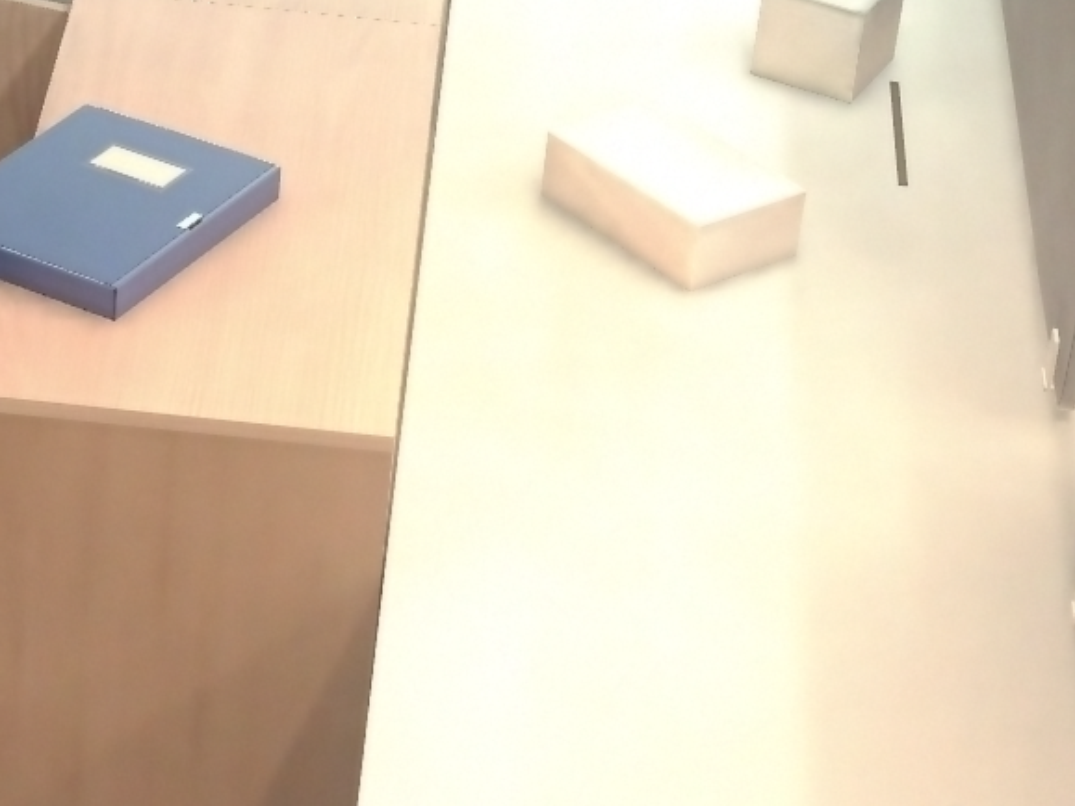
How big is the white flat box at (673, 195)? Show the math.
True span ≈ 28.9 cm
Opposite edges: (560, 126), (779, 260)
Span in pixels = sqrt((779 - 560)^2 + (260 - 126)^2) = 257 px
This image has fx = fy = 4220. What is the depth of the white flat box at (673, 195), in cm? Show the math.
Distance = focal length * true span / span in pixels = 4220 * 28.9 / 257 = 474.5 cm
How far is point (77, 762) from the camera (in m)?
4.237
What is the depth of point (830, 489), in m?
4.271
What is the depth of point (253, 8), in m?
4.740
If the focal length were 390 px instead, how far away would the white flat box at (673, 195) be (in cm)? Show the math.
Distance = focal length * true span / span in pixels = 390 * 28.9 / 257 = 43.9 cm
